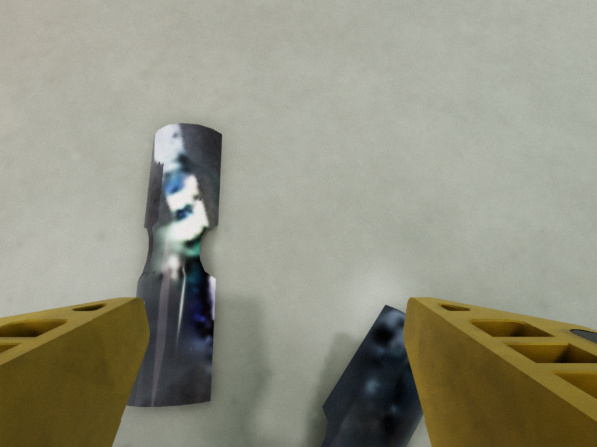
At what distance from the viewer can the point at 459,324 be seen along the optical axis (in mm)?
70

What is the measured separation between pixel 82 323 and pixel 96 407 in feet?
0.063

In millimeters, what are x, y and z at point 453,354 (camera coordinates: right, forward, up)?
(30, 69, -25)

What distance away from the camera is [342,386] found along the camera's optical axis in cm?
13.7

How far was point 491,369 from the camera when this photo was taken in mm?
57

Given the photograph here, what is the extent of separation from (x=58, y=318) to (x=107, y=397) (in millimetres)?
21

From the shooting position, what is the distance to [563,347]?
2.37 inches

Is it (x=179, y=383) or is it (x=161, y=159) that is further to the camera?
(x=161, y=159)

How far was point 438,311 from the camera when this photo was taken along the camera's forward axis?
0.259 feet

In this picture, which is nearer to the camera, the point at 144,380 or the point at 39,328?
the point at 39,328

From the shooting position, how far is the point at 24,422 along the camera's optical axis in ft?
0.184

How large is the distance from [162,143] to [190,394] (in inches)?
4.23

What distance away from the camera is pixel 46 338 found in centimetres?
6.2

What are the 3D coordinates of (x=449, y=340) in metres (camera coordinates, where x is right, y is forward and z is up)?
(0.030, 0.071, -0.023)

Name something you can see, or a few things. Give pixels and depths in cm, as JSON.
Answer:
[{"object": "black plastic component", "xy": [175, 372], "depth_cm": 13.2}]

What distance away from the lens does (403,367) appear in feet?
0.433

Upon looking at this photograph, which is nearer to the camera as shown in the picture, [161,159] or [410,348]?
[410,348]

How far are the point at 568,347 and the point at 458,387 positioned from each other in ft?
0.065
